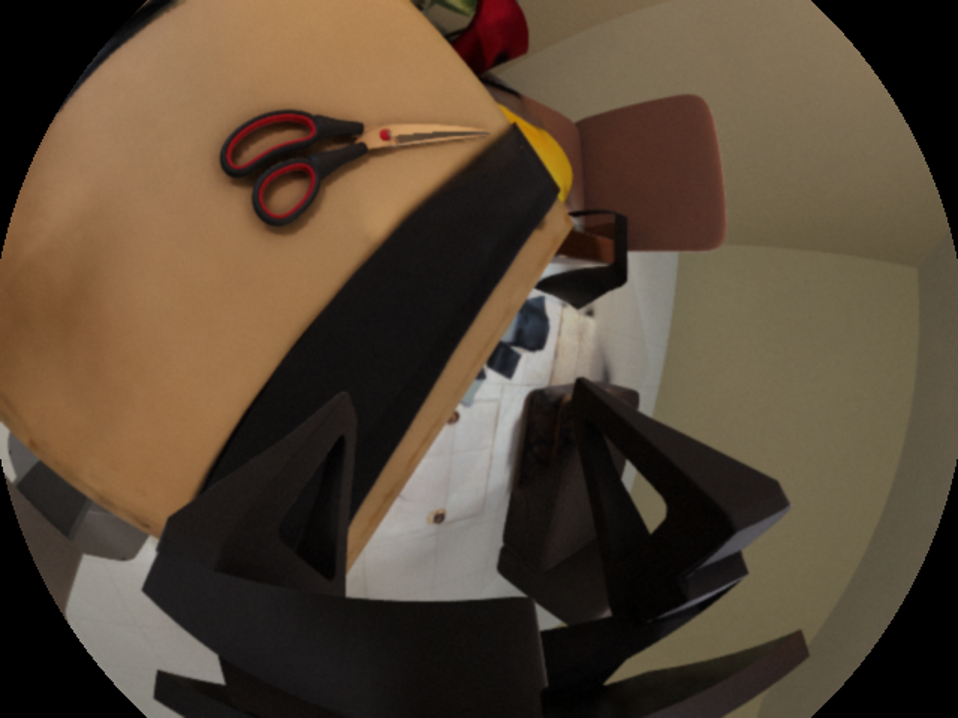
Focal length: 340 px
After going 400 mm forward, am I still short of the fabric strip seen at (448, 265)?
no
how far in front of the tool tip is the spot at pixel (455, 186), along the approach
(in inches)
approximately 8.6 in
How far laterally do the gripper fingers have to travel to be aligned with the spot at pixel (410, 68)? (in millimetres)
left 35 mm
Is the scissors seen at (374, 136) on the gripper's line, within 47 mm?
no
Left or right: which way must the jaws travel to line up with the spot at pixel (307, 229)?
left
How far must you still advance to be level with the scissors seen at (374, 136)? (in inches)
approximately 7.3 in
